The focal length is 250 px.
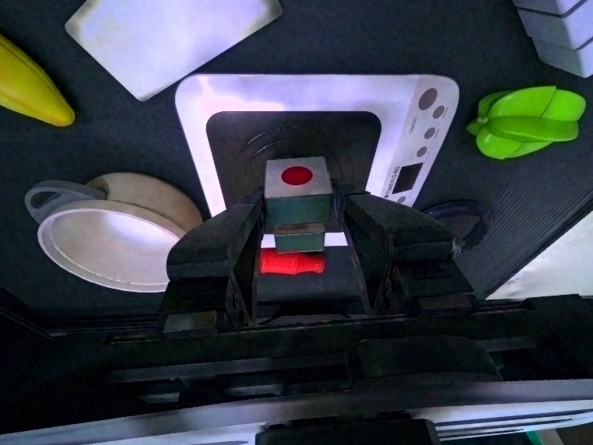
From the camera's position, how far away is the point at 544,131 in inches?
6.26

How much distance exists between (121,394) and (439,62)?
23.6 centimetres

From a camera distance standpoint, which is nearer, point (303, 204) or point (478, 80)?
point (303, 204)

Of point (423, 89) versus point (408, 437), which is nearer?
point (408, 437)

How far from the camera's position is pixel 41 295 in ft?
1.17

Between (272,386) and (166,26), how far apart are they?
189 millimetres

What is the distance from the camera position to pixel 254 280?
0.12 metres

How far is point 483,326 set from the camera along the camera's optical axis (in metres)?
0.07

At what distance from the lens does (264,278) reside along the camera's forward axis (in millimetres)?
354

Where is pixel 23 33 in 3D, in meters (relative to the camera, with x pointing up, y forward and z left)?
(0.111, 0.146, 0.160)

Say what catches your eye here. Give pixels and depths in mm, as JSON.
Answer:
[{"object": "yellow banana", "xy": [28, 77], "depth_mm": 143}, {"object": "white pot", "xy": [120, 218], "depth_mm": 253}, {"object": "green toy", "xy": [566, 110], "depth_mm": 165}, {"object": "white block", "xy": [576, 20], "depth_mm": 124}]

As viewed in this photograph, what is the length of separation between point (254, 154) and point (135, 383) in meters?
0.14

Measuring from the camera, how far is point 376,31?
0.15 meters

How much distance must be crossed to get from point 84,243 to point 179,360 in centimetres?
23.9

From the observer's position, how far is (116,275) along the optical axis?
0.814 ft

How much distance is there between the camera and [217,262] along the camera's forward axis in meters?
0.08

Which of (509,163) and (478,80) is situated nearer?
(478,80)

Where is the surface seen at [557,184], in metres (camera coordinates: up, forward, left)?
(0.039, 0.254, -0.265)
